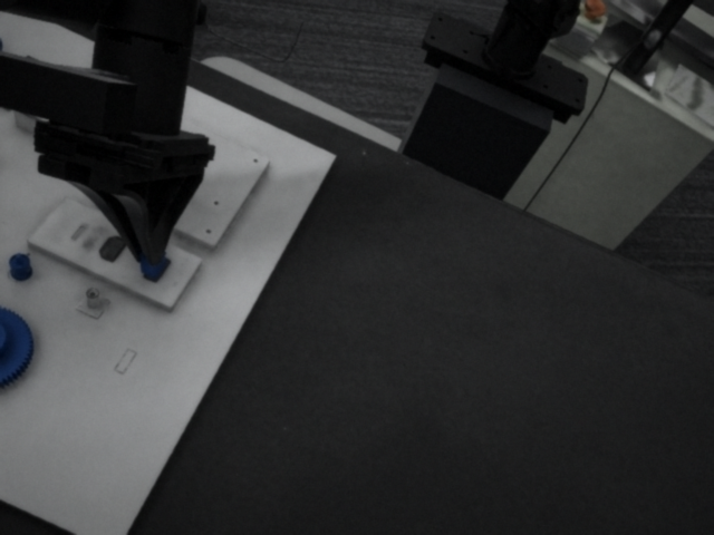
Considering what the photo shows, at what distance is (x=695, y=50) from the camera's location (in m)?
1.432

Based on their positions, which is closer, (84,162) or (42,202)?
(84,162)

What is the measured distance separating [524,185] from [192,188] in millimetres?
1198

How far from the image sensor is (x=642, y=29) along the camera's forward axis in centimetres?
144.8

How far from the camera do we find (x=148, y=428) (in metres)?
0.462

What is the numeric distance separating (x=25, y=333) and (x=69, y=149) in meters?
0.142

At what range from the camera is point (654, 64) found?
1371 millimetres

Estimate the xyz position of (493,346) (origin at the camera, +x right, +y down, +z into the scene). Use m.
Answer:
(0.115, 0.066, 0.585)

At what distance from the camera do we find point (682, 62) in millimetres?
1417

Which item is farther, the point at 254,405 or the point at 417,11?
the point at 417,11

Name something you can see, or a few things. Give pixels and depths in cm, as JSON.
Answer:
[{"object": "cabinet", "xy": [599, 191], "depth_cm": 148.2}, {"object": "blue stepped cylinder", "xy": [20, 264], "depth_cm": 48.7}]

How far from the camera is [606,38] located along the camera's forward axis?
4.512 feet

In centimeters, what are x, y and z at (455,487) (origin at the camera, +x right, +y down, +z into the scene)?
(7.2, 16.0, 50.5)

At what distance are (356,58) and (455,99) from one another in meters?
1.239

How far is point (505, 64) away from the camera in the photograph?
30.40 inches

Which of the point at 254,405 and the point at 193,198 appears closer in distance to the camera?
the point at 254,405

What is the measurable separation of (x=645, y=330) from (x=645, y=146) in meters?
0.836

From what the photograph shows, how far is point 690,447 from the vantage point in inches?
22.94
